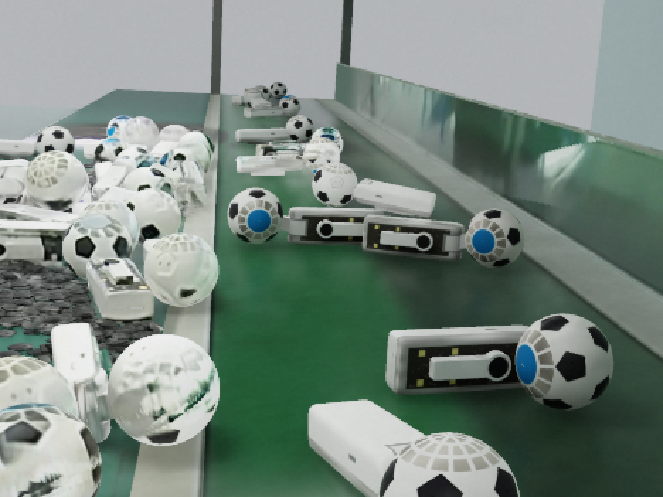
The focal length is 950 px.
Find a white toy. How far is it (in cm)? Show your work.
Position in the image: (574, 371)
Edge pixels: (387, 362), (613, 362)
Span in the image = 613 - 387 = 226 px
True span ≈ 14.8 cm
Depth = focal length × true span / span in the image = 950 × 14.8 / 226 = 62.2 cm
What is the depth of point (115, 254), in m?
0.870
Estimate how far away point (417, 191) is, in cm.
132.5
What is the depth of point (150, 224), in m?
1.016
